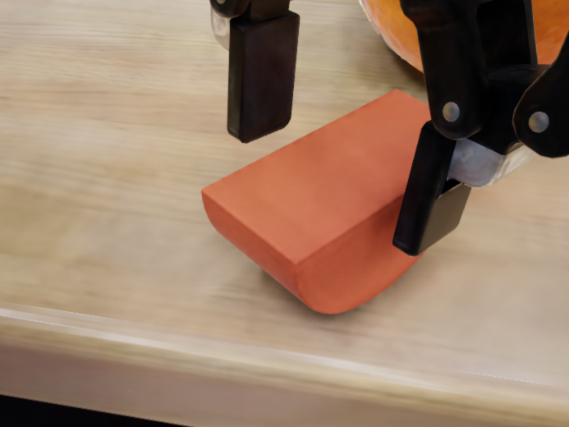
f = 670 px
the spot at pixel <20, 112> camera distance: 0.272 metres
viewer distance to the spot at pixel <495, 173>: 0.143 metres
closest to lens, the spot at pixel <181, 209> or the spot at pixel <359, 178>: The spot at pixel <359, 178>
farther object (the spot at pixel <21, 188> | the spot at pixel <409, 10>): The spot at pixel <21, 188>
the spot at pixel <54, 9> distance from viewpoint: 0.346 metres
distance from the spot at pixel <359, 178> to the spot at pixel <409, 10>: 0.058 metres
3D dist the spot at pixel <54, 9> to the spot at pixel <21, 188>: 0.148 metres
